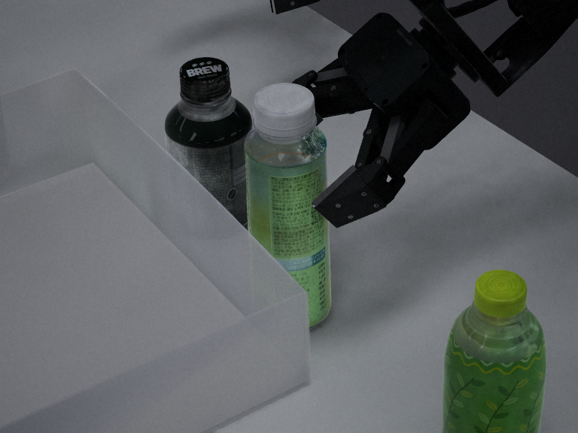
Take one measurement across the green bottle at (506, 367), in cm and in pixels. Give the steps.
Actual size ~ 6.0 cm
Endpoints: (444, 366), (546, 369)
Apparent size = sqrt((546 - 444)**2 + (369 - 366)**2) = 102 px
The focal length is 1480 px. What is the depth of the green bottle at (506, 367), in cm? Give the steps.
Depth = focal length * actual size / apparent size = 1480 * 6.0 / 102 = 87.1 cm
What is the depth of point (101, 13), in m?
1.419
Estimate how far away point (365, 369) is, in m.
1.015
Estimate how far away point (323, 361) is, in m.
1.023
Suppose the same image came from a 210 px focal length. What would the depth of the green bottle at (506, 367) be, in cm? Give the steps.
Depth = focal length * actual size / apparent size = 210 * 6.0 / 102 = 12.4 cm
